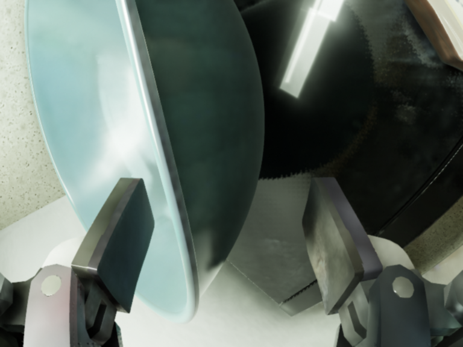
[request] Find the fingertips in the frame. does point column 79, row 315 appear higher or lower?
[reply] Lower.
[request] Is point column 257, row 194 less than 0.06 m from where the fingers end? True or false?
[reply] False.
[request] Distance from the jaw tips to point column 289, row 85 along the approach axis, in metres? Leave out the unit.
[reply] 0.095
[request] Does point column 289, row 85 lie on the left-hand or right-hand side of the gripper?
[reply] right
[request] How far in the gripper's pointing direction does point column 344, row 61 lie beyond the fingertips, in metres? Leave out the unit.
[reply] 0.073
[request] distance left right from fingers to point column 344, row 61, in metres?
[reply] right by 0.068
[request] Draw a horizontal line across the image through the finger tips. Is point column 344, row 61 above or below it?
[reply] Above.
